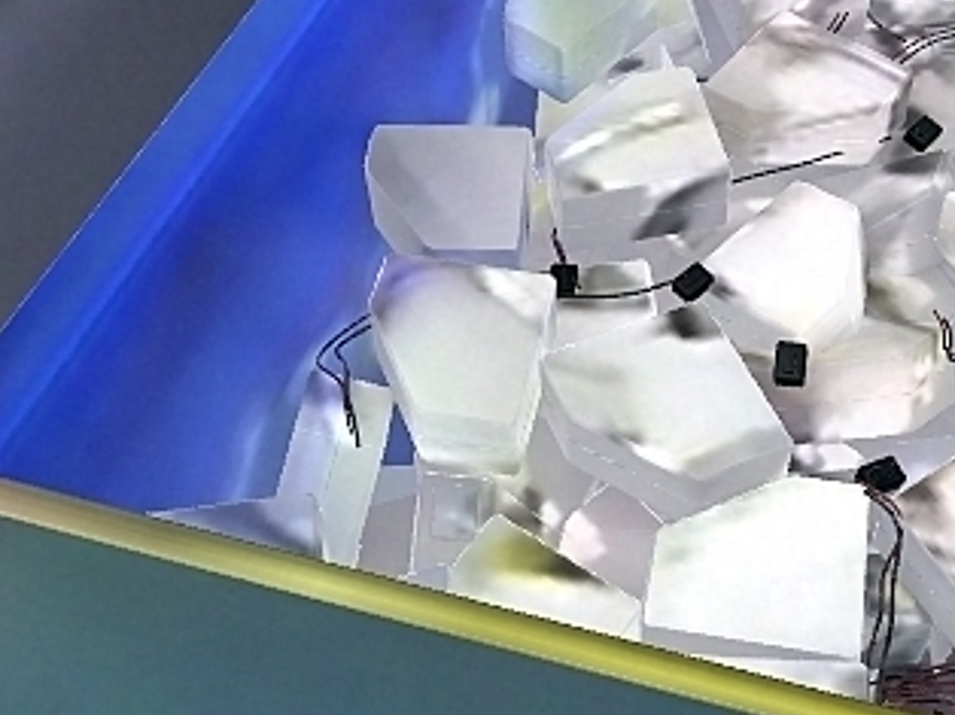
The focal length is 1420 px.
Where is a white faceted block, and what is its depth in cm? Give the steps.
Pixel: (618, 387)
Opposite edges: (566, 456), (753, 379)
Apparent size = √((753 − 566)² + (456 − 379)²) = 202 px
True size ≈ 5.2 cm
Distance = focal length × true size / apparent size = 1420 × 5.2 / 202 = 36.6 cm
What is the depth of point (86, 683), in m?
0.158
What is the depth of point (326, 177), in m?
0.397
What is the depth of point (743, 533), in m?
0.341
